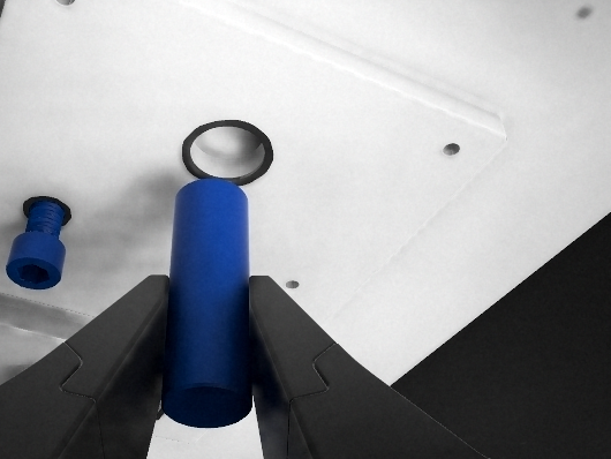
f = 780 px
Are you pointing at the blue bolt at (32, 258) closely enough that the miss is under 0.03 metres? No.
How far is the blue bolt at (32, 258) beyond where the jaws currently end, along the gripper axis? 0.020 metres.
